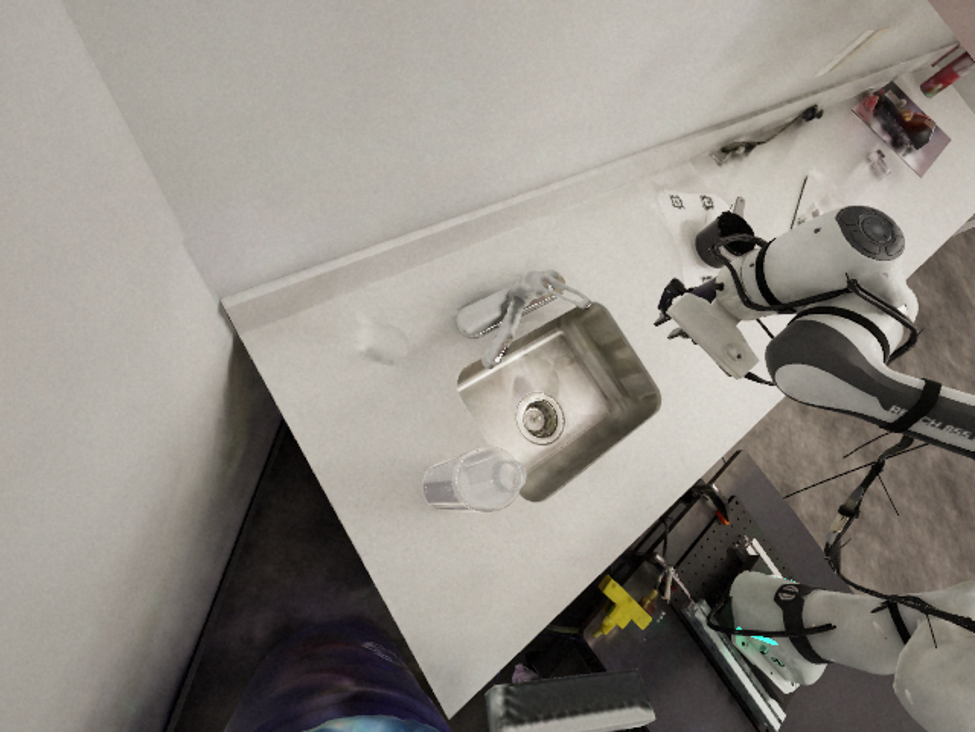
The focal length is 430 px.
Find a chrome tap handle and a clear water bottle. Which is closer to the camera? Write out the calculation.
Chrome tap handle: pixel (532, 282), depth ≈ 72.5 cm
Clear water bottle: pixel (456, 476), depth ≈ 47.9 cm
Comparison: 47.9 < 72.5
Answer: clear water bottle
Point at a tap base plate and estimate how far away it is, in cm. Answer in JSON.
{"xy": [476, 313], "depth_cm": 77.2}
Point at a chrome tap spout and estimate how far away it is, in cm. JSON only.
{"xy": [491, 353], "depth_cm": 60.6}
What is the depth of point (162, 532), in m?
0.61
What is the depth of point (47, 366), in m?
0.30
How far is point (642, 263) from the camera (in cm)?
96.9
